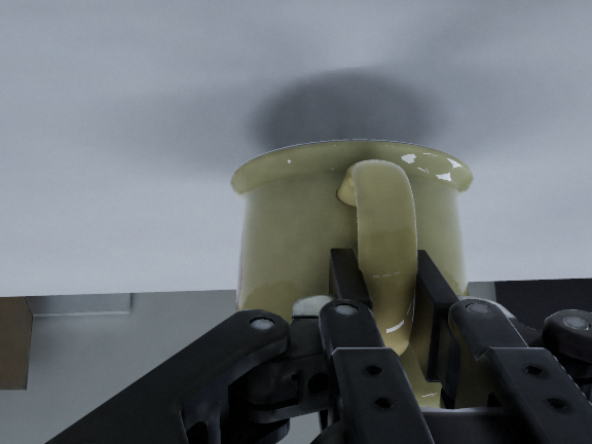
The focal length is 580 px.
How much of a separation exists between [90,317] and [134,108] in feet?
5.270

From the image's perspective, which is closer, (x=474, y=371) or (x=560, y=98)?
(x=474, y=371)

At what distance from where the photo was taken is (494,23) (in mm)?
178

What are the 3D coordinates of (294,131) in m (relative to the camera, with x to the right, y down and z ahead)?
(-0.001, -0.038, 0.244)

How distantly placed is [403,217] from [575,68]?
9.7 cm

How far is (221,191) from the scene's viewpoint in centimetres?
31.2

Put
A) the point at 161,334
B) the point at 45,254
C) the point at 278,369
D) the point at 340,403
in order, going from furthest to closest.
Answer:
the point at 161,334
the point at 45,254
the point at 278,369
the point at 340,403

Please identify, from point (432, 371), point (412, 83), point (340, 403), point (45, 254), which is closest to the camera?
point (340, 403)

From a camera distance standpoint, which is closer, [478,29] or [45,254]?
[478,29]

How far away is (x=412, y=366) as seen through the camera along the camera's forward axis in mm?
181

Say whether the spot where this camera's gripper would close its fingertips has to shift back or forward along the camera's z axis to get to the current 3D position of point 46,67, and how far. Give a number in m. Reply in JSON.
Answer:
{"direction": "forward", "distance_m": 0.020}

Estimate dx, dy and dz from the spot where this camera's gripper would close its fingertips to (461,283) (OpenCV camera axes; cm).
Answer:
(3.4, 0.4, 2.9)

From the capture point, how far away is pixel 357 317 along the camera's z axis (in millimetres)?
125

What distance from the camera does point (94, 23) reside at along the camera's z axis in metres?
0.173

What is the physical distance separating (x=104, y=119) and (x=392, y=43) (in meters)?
0.118

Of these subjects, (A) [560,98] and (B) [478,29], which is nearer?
(B) [478,29]

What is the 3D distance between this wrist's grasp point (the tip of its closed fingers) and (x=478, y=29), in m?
0.083

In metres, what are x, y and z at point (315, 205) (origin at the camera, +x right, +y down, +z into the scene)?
(0.006, -0.006, 0.194)

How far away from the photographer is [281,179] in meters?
0.204

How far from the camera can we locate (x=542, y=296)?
157.1cm

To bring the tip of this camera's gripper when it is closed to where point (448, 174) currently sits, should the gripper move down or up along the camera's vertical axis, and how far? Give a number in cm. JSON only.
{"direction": "up", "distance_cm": 3.4}

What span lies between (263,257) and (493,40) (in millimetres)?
102

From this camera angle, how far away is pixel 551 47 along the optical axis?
191 mm

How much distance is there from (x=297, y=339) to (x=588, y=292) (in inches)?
64.38

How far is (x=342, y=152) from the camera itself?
0.193m

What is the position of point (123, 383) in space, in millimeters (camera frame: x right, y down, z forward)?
(-489, 459, 1631)

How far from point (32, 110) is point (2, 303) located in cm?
144.2
